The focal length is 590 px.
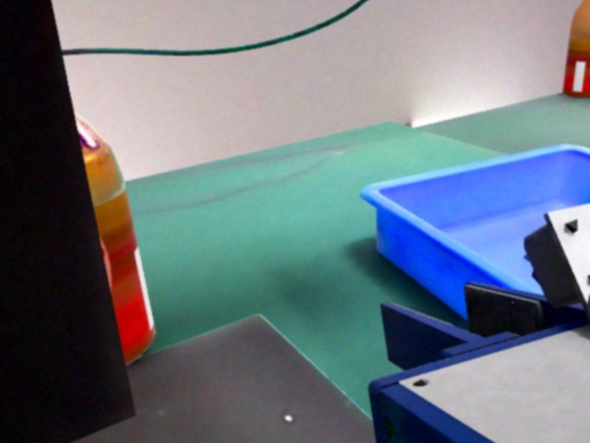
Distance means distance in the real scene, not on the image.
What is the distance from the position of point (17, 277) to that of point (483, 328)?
0.20 metres

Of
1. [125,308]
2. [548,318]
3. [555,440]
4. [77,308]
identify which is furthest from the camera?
[125,308]

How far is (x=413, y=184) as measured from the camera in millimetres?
524

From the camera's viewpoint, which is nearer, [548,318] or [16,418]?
[16,418]

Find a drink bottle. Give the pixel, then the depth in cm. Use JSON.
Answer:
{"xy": [587, 33], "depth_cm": 98.5}

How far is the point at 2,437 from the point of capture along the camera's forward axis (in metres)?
0.16

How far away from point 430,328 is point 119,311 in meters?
0.23

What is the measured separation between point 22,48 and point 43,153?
24 millimetres

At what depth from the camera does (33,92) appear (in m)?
0.14

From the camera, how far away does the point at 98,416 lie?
0.17 metres

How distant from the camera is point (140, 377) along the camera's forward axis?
0.39m

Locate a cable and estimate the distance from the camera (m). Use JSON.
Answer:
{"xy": [284, 38], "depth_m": 0.347}

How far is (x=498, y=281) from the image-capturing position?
0.36 meters

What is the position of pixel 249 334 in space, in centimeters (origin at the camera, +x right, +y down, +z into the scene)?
(-3.3, 8.0, 42.3)

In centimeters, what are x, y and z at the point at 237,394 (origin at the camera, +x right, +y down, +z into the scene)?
(-3.5, 10.6, 36.5)

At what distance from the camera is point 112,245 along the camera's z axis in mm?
368

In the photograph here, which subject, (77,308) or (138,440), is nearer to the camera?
(77,308)

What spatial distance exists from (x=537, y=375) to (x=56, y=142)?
0.419ft

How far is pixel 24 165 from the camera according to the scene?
0.467 feet
